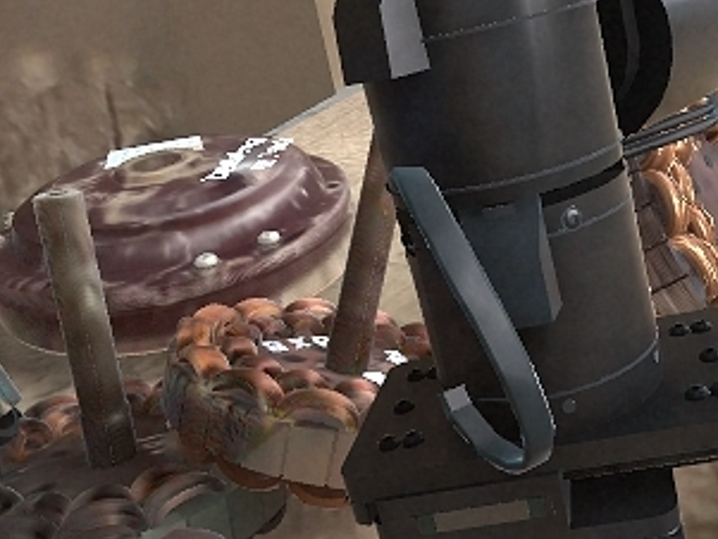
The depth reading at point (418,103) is 18.6 centimetres.
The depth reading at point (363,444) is 22.6 centimetres.
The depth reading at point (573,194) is 18.9 centimetres.
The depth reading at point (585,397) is 19.7 centimetres.
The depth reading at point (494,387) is 20.2 centimetres.
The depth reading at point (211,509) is 37.3 centimetres.
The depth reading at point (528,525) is 20.2 centimetres.
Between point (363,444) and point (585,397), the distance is 5.9 centimetres.
